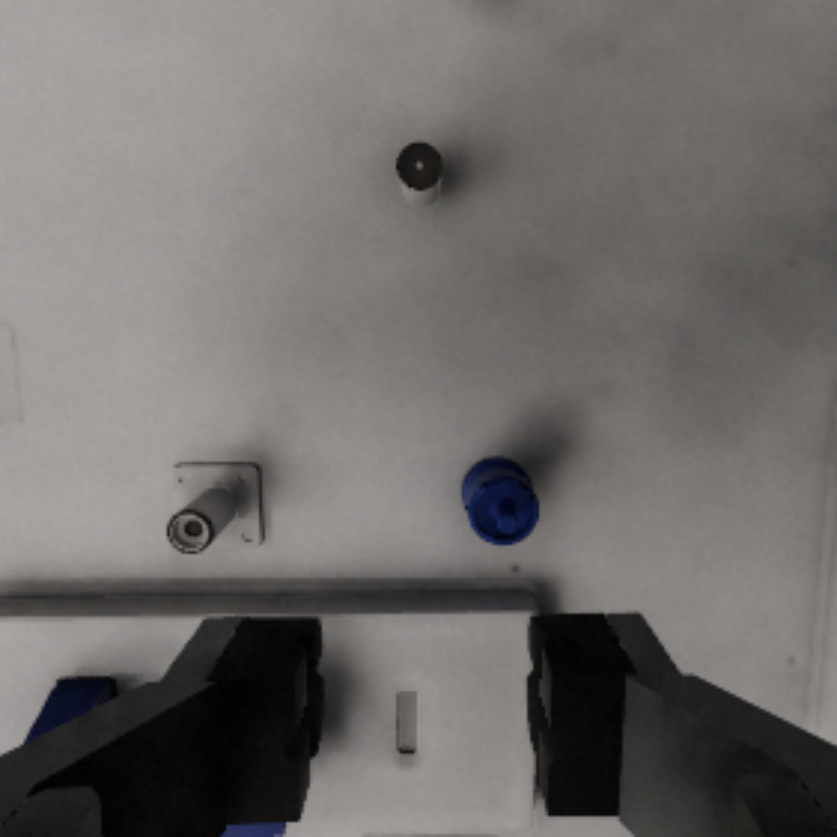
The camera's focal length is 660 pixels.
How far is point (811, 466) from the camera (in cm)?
14.0
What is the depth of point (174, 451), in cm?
13.5
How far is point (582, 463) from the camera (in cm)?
13.8
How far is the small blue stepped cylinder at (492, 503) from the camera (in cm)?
12.4
